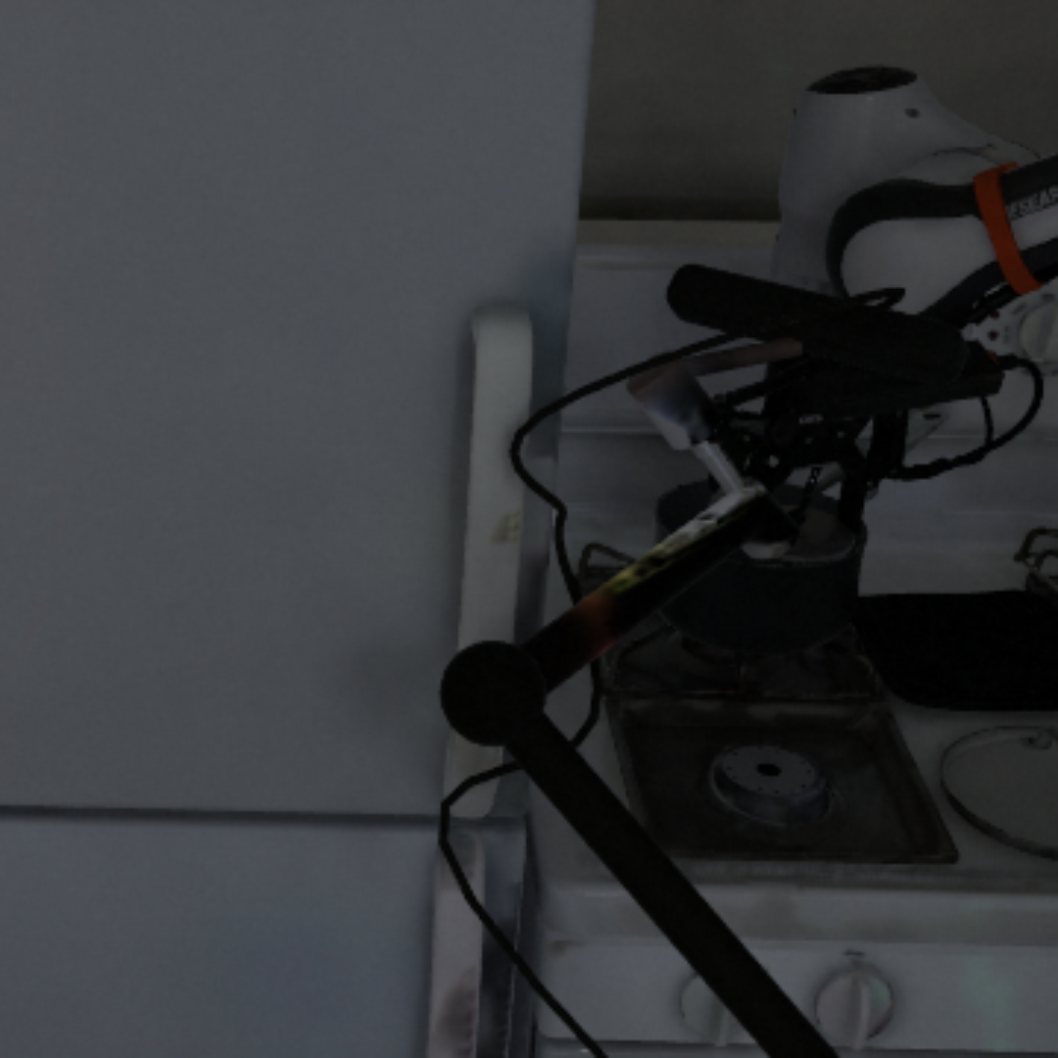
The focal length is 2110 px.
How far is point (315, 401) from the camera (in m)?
1.172
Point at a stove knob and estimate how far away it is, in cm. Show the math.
Location: (859, 1003)
Edges: (826, 1034), (881, 978)
Apparent size = sqrt((881 - 826)^2 + (1034 - 978)^2) = 78 px
Actual size ≈ 5.4 cm
Depth = focal length * actual size / apparent size = 2110 * 5.4 / 78 = 146.1 cm
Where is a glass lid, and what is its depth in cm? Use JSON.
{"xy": [1053, 806], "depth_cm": 149.5}
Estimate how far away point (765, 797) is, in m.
1.528
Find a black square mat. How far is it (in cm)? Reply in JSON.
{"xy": [956, 674], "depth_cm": 168.4}
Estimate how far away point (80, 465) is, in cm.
119.4
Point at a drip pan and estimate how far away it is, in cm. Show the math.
Location: (689, 730)
Edges: (623, 777), (925, 783)
Apparent size = sqrt((925 - 623)^2 + (783 - 777)^2) = 302 px
Actual size ≈ 22.2 cm
Depth = focal length * actual size / apparent size = 2110 * 22.2 / 302 = 155.1 cm
